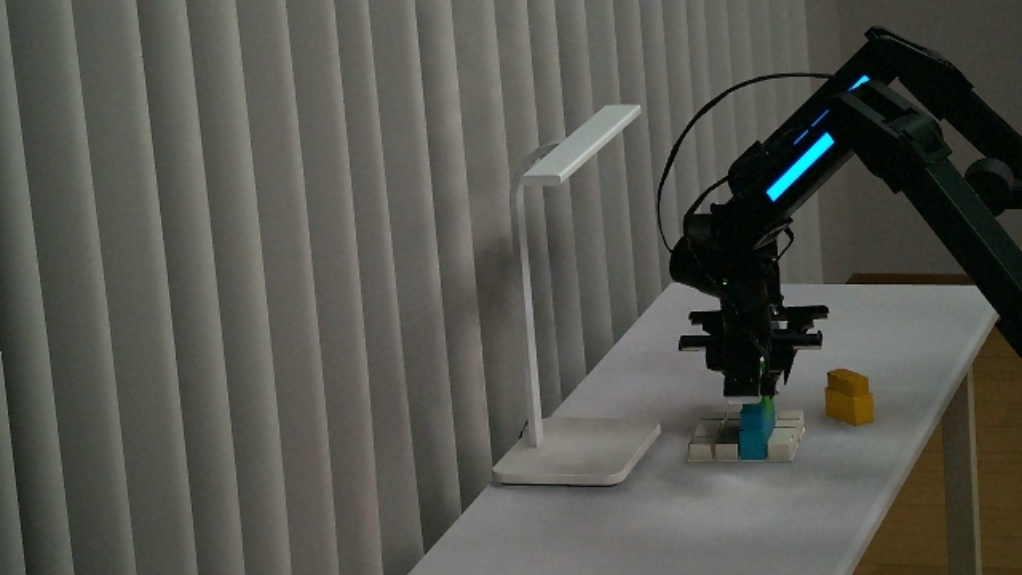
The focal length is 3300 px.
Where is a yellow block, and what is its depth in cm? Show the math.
Position in the image: (840, 395)
Edge pixels: (847, 369), (850, 424)
Span in the image = √((850 - 847)² + (424 - 369)²) = 55 px
Actual span ≈ 7.1 cm
Distance from the camera = focal length × actual span / span in the image = 3300 × 7.1 / 55 = 426.0 cm
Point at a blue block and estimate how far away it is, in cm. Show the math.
Position in the image: (759, 430)
Edge pixels: (757, 405), (757, 459)
Span in the image = 459 - 405 = 54 px
Actual span ≈ 6.5 cm
Distance from the camera = focal length × actual span / span in the image = 3300 × 6.5 / 54 = 397.2 cm
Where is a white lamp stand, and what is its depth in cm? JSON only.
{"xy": [572, 462], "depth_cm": 399.1}
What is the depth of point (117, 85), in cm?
310.6
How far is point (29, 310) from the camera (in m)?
2.908
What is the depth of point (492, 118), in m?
4.130
